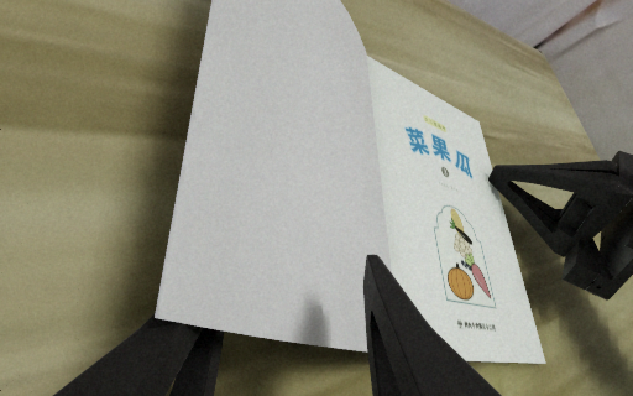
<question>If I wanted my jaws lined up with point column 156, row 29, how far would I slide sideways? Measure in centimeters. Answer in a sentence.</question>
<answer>The side-to-side move that centers the gripper on point column 156, row 29 is 7.0 cm left.</answer>
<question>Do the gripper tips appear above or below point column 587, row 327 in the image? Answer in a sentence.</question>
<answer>The gripper tips appear above point column 587, row 327 in the image.</answer>
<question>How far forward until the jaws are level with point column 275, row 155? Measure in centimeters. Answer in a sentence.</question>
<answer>Only counting the approach direction, point column 275, row 155 is forward of the fingertip plane by 3.4 cm.</answer>
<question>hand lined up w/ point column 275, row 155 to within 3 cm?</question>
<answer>Yep.</answer>
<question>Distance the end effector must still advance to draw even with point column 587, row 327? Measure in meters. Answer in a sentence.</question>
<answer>Ignoring sideways offset, point column 587, row 327 is ahead of the fingertips along the gripper's axis by 0.111 m.</answer>
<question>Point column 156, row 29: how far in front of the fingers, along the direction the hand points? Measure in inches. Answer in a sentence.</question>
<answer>Measured along the approach axis, the fingertips are short of point column 156, row 29 by 4.6 in.</answer>
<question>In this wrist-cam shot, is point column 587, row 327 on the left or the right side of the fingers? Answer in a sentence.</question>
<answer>To reach point column 587, row 327, the hand has to go right.</answer>
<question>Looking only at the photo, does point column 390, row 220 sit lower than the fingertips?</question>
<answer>Nope.</answer>
